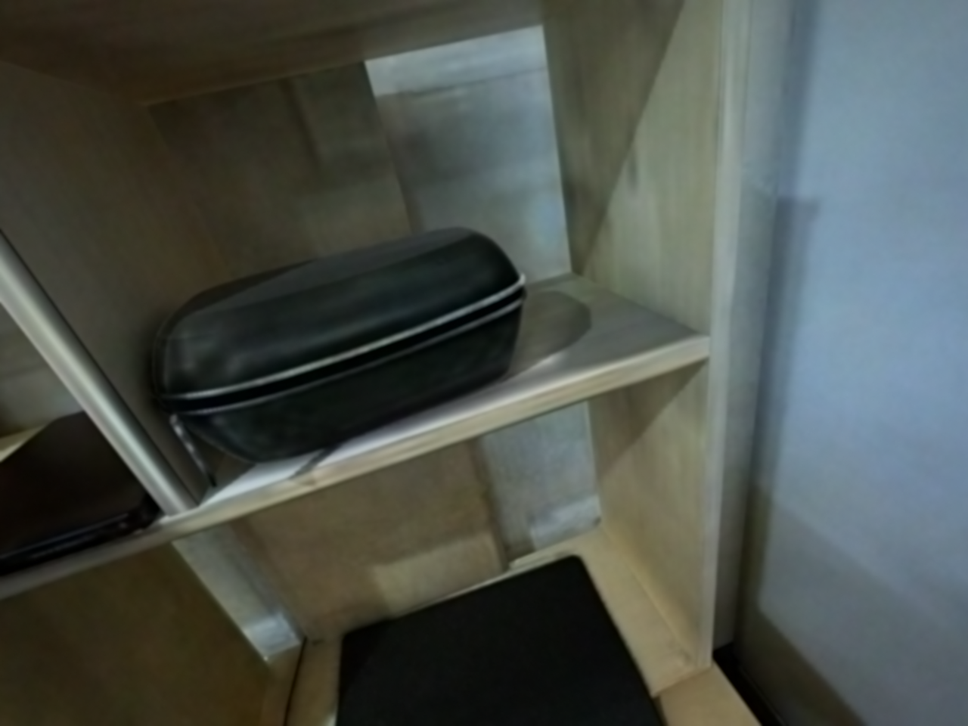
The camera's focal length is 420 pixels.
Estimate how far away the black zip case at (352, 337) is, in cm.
25.8
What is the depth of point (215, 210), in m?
0.414
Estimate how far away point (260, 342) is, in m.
0.247
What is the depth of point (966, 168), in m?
0.425
